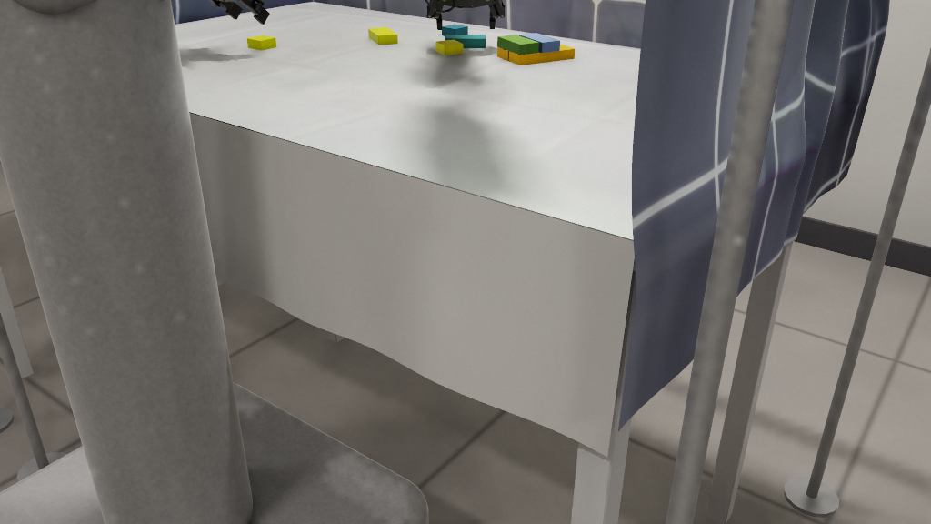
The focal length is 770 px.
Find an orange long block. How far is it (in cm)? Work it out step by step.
Pixel: (522, 58)
Edge pixels: (509, 59), (574, 51)
Span in pixels = sqrt((574 - 509)**2 + (59 - 51)**2) = 65 px
Real span ~ 9.4 cm
Depth = focal length * real span / span in pixels = 770 * 9.4 / 65 = 111.4 cm
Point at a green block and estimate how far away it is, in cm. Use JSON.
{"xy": [524, 44], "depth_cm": 103.2}
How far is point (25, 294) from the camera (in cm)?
196.4
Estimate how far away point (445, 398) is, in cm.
158.9
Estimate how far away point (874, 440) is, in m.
1.480
